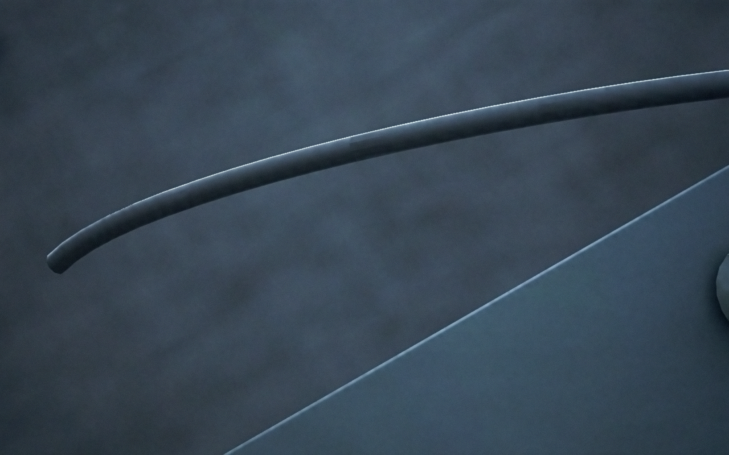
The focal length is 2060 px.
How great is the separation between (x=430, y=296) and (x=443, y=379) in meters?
0.781

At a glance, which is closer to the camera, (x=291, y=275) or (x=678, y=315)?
(x=678, y=315)

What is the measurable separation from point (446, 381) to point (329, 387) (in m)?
0.771

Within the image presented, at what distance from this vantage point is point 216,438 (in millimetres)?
1238

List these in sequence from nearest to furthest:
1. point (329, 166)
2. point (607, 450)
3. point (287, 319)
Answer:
1. point (329, 166)
2. point (607, 450)
3. point (287, 319)

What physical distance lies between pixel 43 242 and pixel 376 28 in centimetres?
25.0

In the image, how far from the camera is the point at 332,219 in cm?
127.5

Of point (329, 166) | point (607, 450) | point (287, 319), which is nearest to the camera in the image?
point (329, 166)

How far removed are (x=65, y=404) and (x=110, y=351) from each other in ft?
0.138

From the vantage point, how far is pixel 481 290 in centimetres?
125.3

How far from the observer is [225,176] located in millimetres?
447

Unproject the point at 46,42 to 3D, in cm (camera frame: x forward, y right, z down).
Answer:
(132.7, -20.5, -11.9)

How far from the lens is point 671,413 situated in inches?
18.43

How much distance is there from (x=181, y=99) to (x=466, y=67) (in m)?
0.181

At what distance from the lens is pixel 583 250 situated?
18.96 inches

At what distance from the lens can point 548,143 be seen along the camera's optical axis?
50.36 inches

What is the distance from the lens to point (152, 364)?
125.5 cm

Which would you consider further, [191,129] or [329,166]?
[191,129]

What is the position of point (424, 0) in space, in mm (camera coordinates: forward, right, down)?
(1316, 38, -145)

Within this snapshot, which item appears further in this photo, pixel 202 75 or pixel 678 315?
pixel 202 75

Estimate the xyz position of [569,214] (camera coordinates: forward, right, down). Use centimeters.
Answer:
(126.4, 12.6, -0.8)

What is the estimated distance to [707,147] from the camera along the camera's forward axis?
4.168 ft

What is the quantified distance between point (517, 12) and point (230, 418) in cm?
31.6
